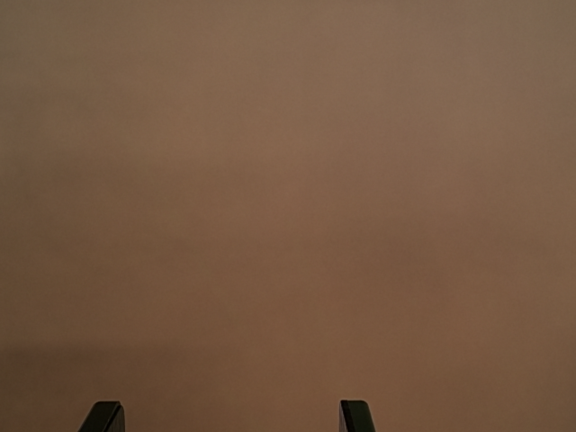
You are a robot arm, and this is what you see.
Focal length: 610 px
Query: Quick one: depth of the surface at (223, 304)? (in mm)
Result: 481 millimeters
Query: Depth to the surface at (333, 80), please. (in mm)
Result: 477 millimeters
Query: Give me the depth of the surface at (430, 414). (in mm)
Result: 502 millimeters
